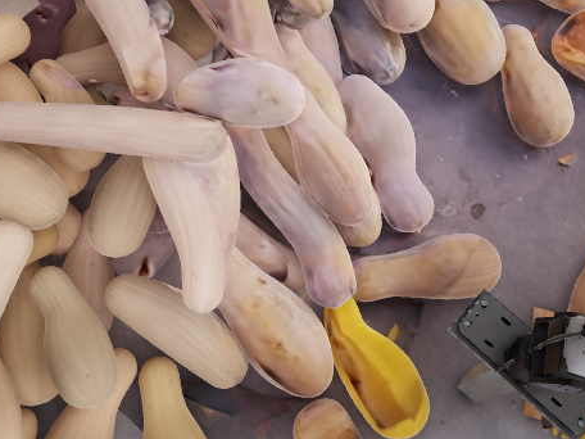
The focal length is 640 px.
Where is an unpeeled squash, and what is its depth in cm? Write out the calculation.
Pixel: (270, 334)
Endpoints: (245, 352), (299, 297)
Size in the image = √((299 - 245)² + (352 - 297)²) = 77 px
Physical size ≈ 13.1 cm
Distance from the camera = focal length × physical size / size in the image = 640 × 13.1 / 77 = 108.9 cm
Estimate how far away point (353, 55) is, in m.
1.373
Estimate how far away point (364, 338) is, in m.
1.127
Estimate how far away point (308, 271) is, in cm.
112.0
